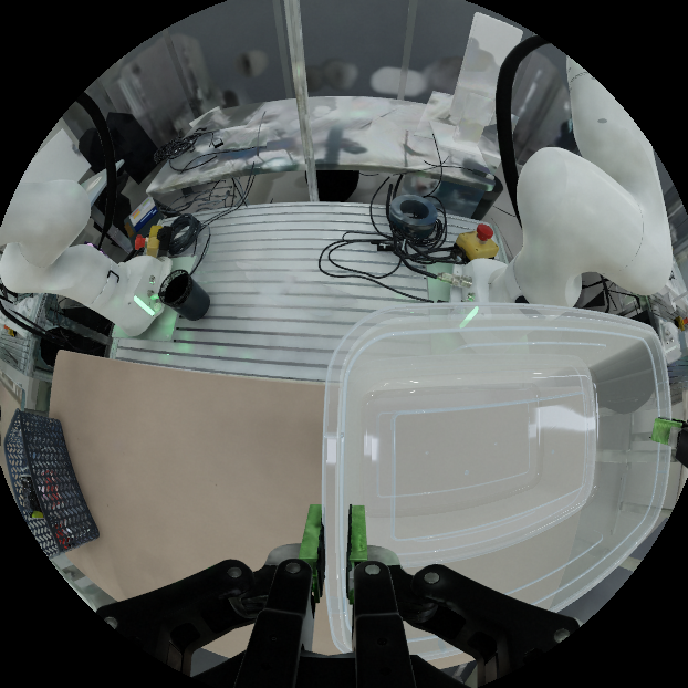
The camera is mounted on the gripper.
The distance between the camera and the pen cup at (191, 300) comes out to 0.446 metres.
The difference in camera distance, the point at (513, 247) minus the emergency stop button at (485, 246), is 0.957 metres.
The camera is separated from the point at (101, 436) by 0.295 metres.
Of the point at (508, 121) and the point at (142, 451), the one nearer the lens is the point at (508, 121).
Ranking the point at (263, 491) and the point at (399, 189) by depth, the farther comes out as the point at (399, 189).
